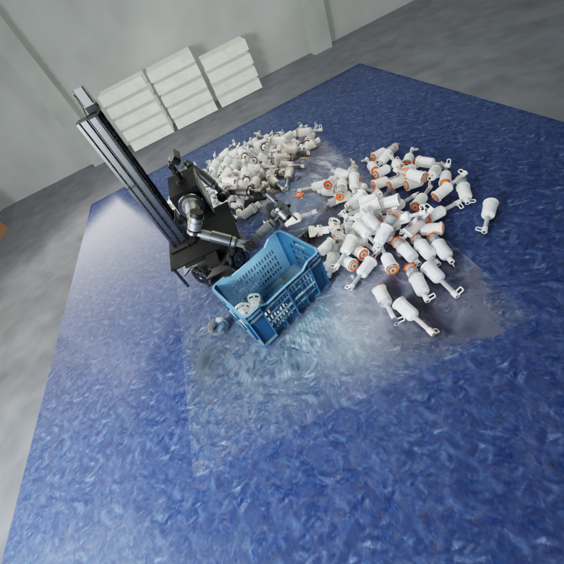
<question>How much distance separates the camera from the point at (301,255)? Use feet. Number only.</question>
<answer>6.7</answer>
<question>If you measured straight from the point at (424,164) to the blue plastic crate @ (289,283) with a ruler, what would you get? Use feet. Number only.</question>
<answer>4.7</answer>
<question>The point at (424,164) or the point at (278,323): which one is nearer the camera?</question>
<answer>point at (278,323)</answer>
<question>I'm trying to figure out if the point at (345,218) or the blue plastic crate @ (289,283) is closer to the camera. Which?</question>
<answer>blue plastic crate @ (289,283)</answer>
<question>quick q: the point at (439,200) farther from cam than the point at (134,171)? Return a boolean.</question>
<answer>true</answer>
